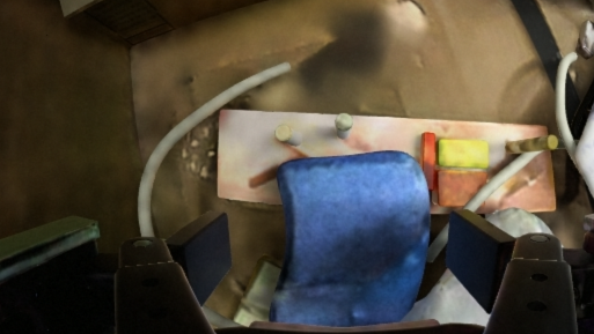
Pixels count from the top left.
I want to touch the spot at pixel column 398, row 4. How should I move, in my own frame? Answer in a sentence.
In the tool frame, the spot at pixel column 398, row 4 is offset from the fingertips by 4.0 centimetres to the right, 12.0 centimetres up and 7.6 centimetres forward.
Gripper-to-spot at pixel column 336, row 306 alignment offset, please. Answer in a sentence.
Getting the TCP in line with the spot at pixel column 336, row 306 takes 0.1 centimetres to the left and 4.1 centimetres down.
Distance from the jaw tips to the blue sponge near column 332, row 222 along the approach axis? Answer in a sentence.
Along the gripper's pointing direction, the blue sponge near column 332, row 222 lies ahead of the fingertips by 1.7 centimetres.
